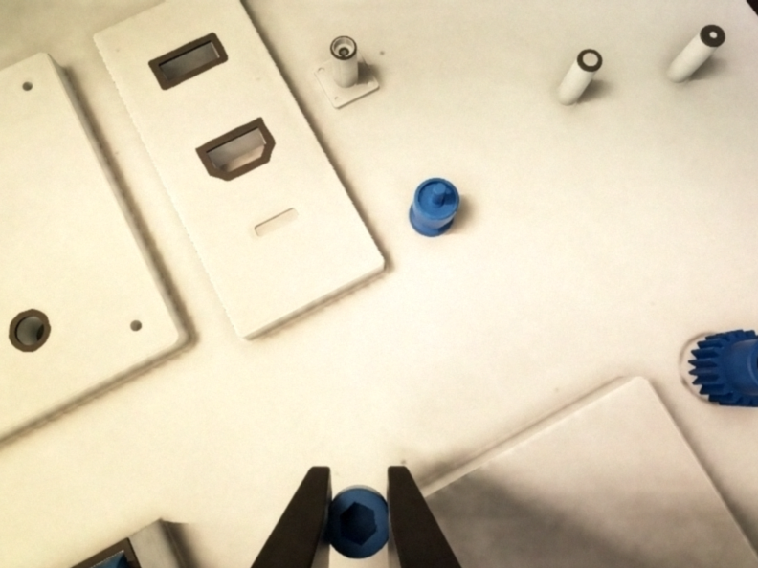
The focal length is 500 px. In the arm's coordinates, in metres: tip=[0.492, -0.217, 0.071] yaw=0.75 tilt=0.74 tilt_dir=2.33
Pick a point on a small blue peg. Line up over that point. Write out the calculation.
Small blue peg: pixel (427, 218)
Spot straight below the gripper: (358, 456)
Error right in the image ~ 0.021 m
Error up in the image ~ 0.069 m
Image right, in the arm's axes = (cos(yaw), sin(yaw)) = (cos(0.75), sin(0.75)) = (0.732, 0.682)
Image up, in the arm's axes = (-sin(yaw), cos(yaw)) = (-0.682, 0.732)
Move = error right * image right + error up * image up = 0.021 * (0.732, 0.682) + 0.069 * (-0.682, 0.732) = (-0.032, 0.065) m
Target = tip + move = (0.492, -0.217) + (-0.032, 0.065) = (0.460, -0.152) m
Length of the move = sqrt((-0.032)**2 + 0.065**2) = 0.072 m
Lined up before the move (within 0.02 m)? 0.072 >= 0.02, so no
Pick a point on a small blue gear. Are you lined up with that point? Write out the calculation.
Small blue gear: pixel (745, 362)
Spot straight below the gripper: (358, 456)
Error right in the image ~ 0.105 m
Error up in the image ~ 0.026 m
Image right, in the arm's axes = (cos(yaw), sin(yaw)) = (cos(0.75), sin(0.75)) = (0.732, 0.682)
Image up, in the arm's axes = (-sin(yaw), cos(yaw)) = (-0.682, 0.732)
Move = error right * image right + error up * image up = 0.105 * (0.732, 0.682) + 0.026 * (-0.682, 0.732) = (0.059, 0.091) m
Target = tip + move = (0.492, -0.217) + (0.059, 0.091) = (0.551, -0.126) m
Length of the move = sqrt(0.059**2 + 0.091**2) = 0.108 m
Lined up (within 0.02 m)? 0.108 >= 0.02, so no
